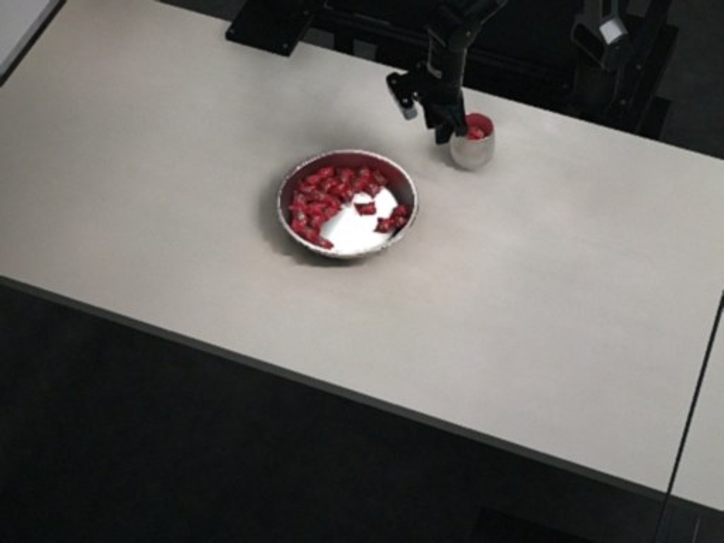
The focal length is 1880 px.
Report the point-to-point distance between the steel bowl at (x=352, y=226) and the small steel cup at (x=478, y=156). 24 cm
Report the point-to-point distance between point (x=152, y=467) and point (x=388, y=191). 88 cm
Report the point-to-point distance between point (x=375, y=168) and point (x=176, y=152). 34 cm
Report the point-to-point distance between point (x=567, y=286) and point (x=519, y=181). 24 cm
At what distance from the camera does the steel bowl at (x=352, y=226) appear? 307 cm
